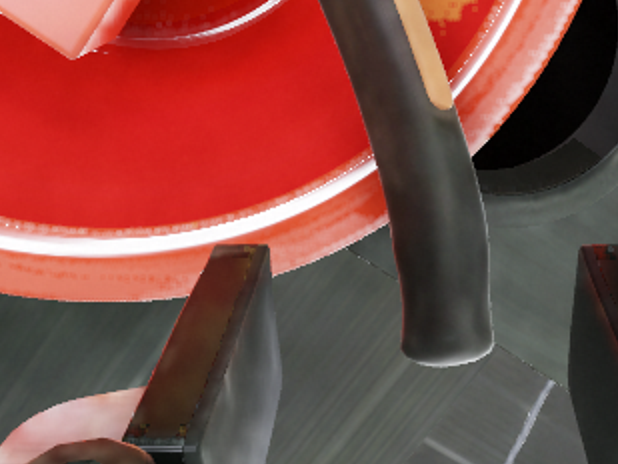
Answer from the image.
### i need the depth for pixel <431, 241>
Reply in plain English.
The depth at pixel <431, 241> is 13.6 cm.

### Find the depth of pixel <413, 301>. Reply in plain English.
The distance between the camera and pixel <413, 301> comes out to 13.8 cm.

### How far into the scene is the pliers @ <417, 165>, counting from the camera? Reply in plain English.
The pliers @ <417, 165> are at a depth of 14.0 cm.

### Distance, pixel <417, 225> to the pliers @ <417, 165>? Reply in plain English.
Going straight from pixel <417, 225> to the pliers @ <417, 165> covers 1.0 cm.

### Please report the distance between the lens and pixel <291, 225>. Reply in plain English.
Pixel <291, 225> sits 16.1 cm from the camera.

### More than 8 cm between the camera and pixel <267, 225>?
yes

### What depth would a depth sensor at the camera report for pixel <139, 223>? Reply in plain English.
From where the picture was taken, pixel <139, 223> is about 16.4 cm away.

